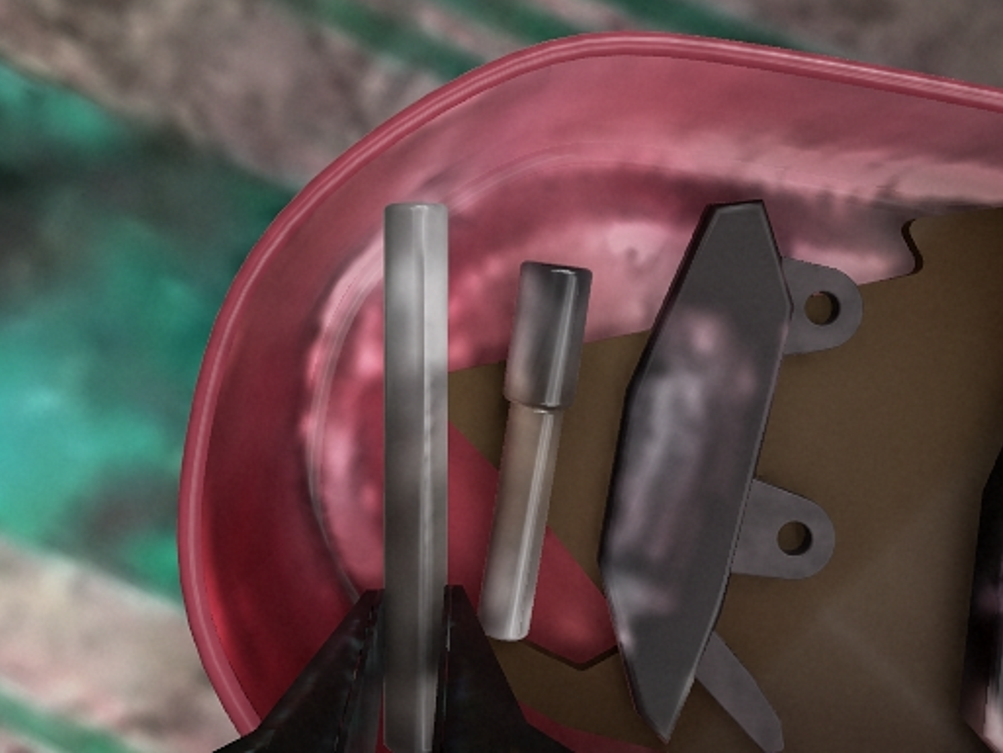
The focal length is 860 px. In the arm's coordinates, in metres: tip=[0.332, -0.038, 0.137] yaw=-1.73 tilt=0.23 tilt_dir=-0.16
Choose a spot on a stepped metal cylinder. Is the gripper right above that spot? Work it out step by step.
Stepped metal cylinder: pixel (550, 284)
Where the gripper would land: (436, 485)
Offset right in the picture ≈ 0.019 m
Offset up in the picture ≈ 0.034 m
Picture right, in the arm's axes = (cos(yaw), sin(yaw)) = (cos(-1.73), sin(-1.73)) = (-0.159, -0.987)
Picture up, in the arm's axes = (-sin(yaw), cos(yaw)) = (0.987, -0.159)
Move = offset right × picture right + offset up × picture up = 0.019 × (-0.159, -0.987) + 0.034 × (0.987, -0.159) = (0.031, -0.024) m
Target = tip + move = (0.332, -0.038) + (0.031, -0.024) = (0.363, -0.062) m
Length of the move = √(0.031² + (-0.024)²) = 0.039 m
Lined up (within 0.02 m)? 0.039 ≥ 0.02, so no
